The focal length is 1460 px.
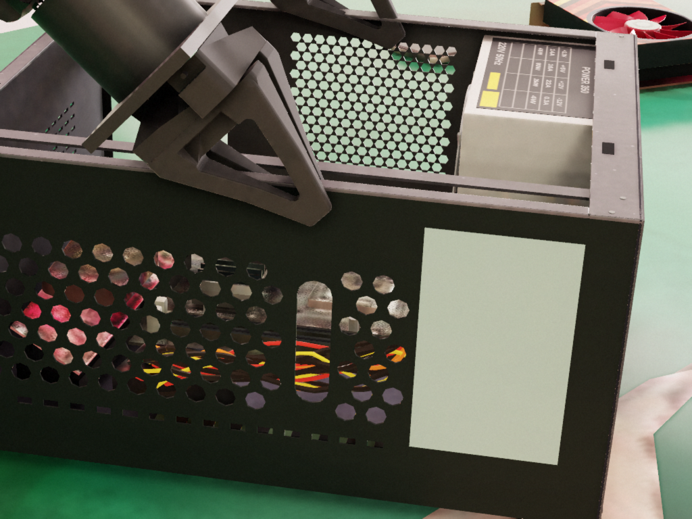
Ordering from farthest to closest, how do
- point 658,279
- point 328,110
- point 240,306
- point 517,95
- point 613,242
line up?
1. point 328,110
2. point 658,279
3. point 517,95
4. point 240,306
5. point 613,242

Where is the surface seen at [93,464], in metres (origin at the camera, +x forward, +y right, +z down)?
(0.771, -0.133, 0.108)

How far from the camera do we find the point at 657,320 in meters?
0.94

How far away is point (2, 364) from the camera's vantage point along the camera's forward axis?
742mm

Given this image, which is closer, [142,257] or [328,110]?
[142,257]

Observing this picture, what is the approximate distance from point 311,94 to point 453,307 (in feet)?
0.96

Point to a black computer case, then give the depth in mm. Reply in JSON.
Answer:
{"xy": [499, 332], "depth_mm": 686}

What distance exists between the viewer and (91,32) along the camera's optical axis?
626mm

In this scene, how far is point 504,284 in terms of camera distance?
674mm

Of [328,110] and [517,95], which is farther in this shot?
[328,110]

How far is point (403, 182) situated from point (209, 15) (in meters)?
0.34

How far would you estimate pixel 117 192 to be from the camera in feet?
2.25

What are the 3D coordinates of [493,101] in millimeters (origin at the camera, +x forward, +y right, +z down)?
(798, 81, -87)

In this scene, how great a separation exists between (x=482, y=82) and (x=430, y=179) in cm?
15.3

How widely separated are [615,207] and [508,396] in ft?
0.35

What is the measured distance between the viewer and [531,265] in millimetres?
668

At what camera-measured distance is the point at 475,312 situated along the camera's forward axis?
683 millimetres

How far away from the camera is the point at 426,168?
1141 mm
